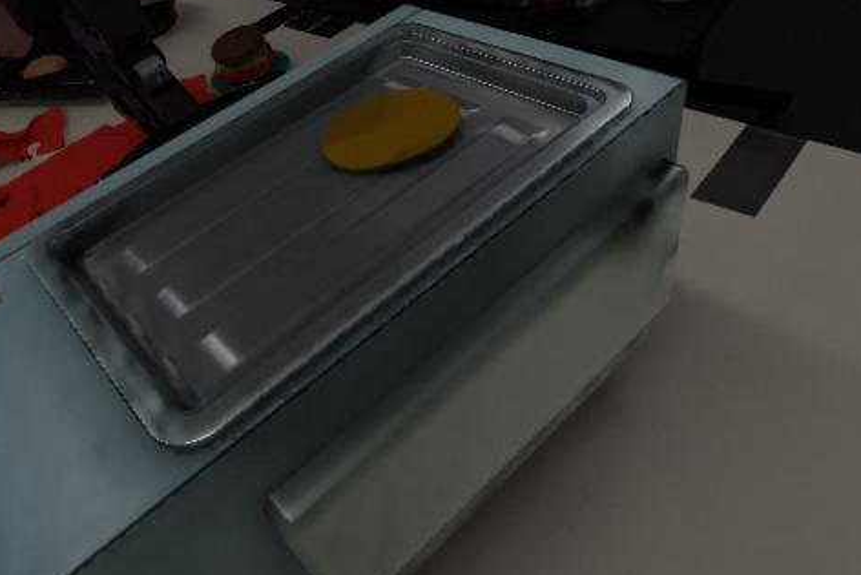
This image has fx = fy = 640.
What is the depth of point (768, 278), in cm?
44.5
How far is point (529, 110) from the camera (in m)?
0.293
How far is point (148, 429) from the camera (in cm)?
19.4
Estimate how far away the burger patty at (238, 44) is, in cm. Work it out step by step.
True size ≈ 6.6 cm
Endpoints: (211, 57), (261, 33)
Size in the image = √((261 - 211)² + (57 - 33)²) = 55 px
Distance = focal length · true size / size in the image = 640 · 6.6 / 55 = 76.8 cm
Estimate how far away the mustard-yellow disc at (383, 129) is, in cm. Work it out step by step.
True size ≈ 6.7 cm
Endpoints: (321, 151), (457, 105)
Size in the image = √((457 - 321)² + (151 - 105)²) = 144 px
Distance = focal length · true size / size in the image = 640 · 6.7 / 144 = 29.8 cm
